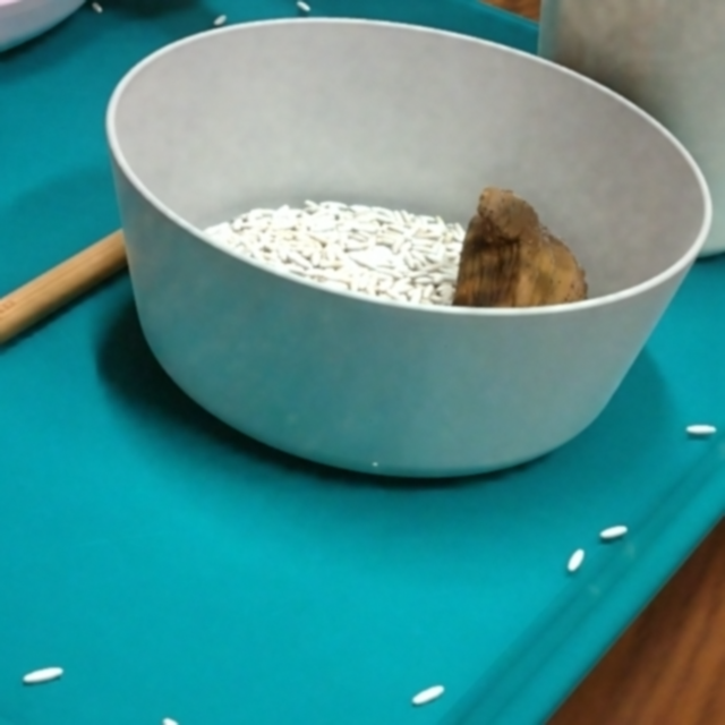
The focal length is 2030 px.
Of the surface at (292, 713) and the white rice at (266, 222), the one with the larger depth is the white rice at (266, 222).
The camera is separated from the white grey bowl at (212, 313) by 37 centimeters.
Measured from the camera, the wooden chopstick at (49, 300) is 41 centimeters away.
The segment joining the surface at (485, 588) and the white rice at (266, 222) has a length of 11 centimeters.
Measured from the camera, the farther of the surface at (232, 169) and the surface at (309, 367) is the surface at (232, 169).
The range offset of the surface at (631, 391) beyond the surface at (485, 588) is 6 centimeters.
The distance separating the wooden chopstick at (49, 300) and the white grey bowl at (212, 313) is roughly 6 centimeters.
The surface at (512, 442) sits 38 centimeters from the camera.
